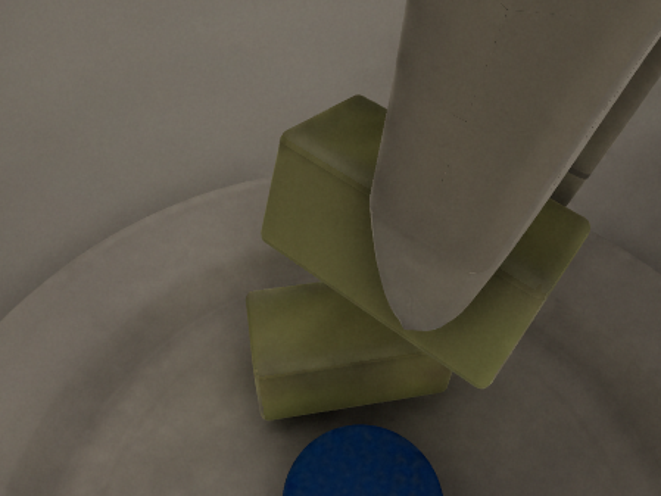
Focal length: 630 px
What distance is the blue block at (356,483) from the camera at? I need it in cm. Number only. 10.2
depth check: the spot at pixel (233,420) beyond the spot at pixel (49,220)? no
Depth to the spot at pixel (220,292), please. I need it in cm. Number only. 15.2
What's the depth of the spot at pixel (50,293) in this frame? I need it in cm. Number only. 13.9
distance camera the spot at pixel (167,324)
I need it in cm. Number only. 14.6
Where along the depth axis is the spot at pixel (0,437), counting from the camera? I need it in cm. Number only. 12.1
